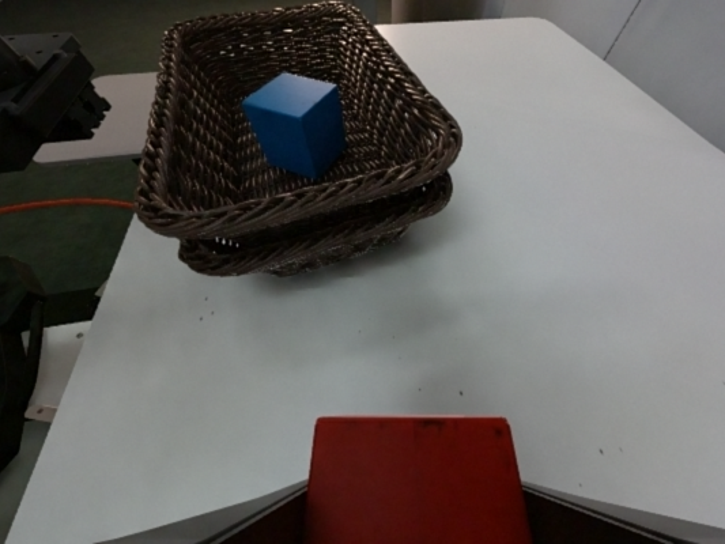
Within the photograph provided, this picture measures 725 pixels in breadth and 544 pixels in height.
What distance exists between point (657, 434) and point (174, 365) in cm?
33.6

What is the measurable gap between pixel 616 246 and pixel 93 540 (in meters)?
0.432

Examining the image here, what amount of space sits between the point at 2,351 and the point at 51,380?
8.4cm

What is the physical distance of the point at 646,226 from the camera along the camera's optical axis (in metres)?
0.228

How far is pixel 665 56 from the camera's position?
31.8 cm

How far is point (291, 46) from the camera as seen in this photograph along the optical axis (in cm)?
30.5

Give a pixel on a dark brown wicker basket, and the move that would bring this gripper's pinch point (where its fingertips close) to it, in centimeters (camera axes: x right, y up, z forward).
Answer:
(248, 263), offset (-8.1, 7.4, 8.5)

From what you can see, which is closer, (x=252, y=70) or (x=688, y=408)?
(x=688, y=408)

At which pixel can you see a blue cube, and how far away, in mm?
(310, 123), 184 mm

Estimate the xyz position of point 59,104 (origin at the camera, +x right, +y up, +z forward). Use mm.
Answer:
(-272, 154, 268)

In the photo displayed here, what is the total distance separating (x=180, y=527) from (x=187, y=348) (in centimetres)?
20.1

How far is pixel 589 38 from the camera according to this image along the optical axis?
0.426 m

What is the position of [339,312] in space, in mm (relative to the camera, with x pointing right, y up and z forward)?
(-15, -33, 211)

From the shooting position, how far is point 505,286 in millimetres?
209

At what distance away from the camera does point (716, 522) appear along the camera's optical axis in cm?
12.4

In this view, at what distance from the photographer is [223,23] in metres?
0.283

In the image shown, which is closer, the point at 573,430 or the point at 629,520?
the point at 629,520

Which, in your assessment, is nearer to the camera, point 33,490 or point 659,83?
point 33,490

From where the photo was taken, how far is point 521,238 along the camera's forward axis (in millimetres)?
233
